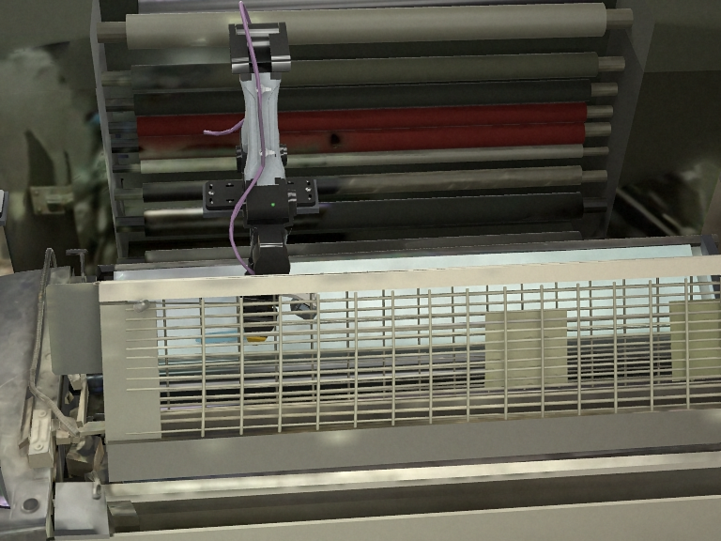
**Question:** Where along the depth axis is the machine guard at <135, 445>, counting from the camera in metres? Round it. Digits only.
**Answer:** 1.8

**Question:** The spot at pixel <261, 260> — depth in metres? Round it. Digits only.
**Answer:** 2.0

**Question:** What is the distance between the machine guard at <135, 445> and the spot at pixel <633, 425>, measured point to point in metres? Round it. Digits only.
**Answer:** 0.7

